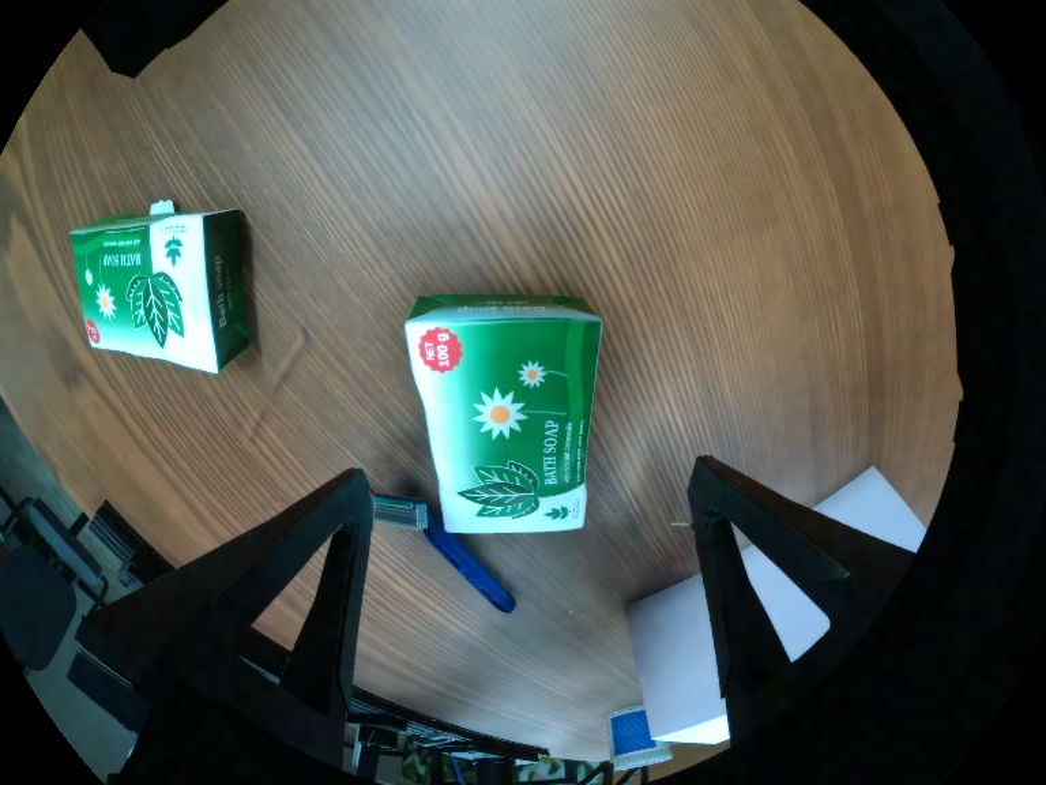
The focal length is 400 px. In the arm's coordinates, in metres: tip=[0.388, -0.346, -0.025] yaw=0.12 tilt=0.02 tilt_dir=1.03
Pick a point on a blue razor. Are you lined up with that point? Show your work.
Blue razor: at (451, 543)
Where the gripper would land: (524, 438)
Offset right in the image ≈ -0.036 m
Offset up in the image ≈ -0.075 m
Image right, in the arm's axes = (cos(yaw), sin(yaw)) = (cos(0.12), sin(0.12)) = (0.993, 0.120)
Image up, in the arm's axes = (-sin(yaw), cos(yaw)) = (-0.120, 0.993)
Move = offset right × image right + offset up × image up = -0.036 × (0.993, 0.120) + (-0.075) × (-0.120, 0.993) = (-0.027, -0.079) m
New position = tip + move = (0.388, -0.346) + (-0.027, -0.079) = (0.361, -0.425) m
Length of the move = √((-0.027)² + (-0.079)²) = 0.083 m
Lined up (within 0.02 m)? 0.083 ≥ 0.02, so no
